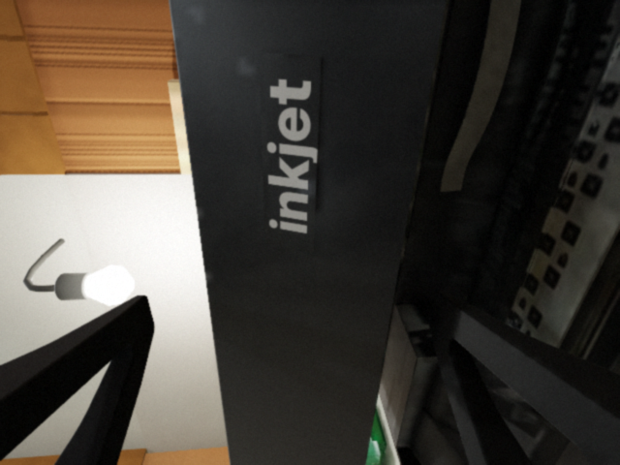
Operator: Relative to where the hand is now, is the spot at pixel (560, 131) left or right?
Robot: Right
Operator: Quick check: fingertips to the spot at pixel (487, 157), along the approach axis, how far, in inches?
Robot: 3.7 inches
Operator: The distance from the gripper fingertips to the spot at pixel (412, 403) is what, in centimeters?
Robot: 14.8 centimeters
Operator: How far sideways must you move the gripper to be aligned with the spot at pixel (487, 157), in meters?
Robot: 0.104 meters right
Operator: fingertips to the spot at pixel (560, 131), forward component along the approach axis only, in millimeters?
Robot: 68 millimeters
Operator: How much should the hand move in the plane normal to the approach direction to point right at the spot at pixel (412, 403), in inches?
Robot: 2.7 inches right and 4.8 inches down
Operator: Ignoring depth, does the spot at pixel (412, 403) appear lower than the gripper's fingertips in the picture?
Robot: Yes
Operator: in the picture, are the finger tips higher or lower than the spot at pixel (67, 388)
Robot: Higher
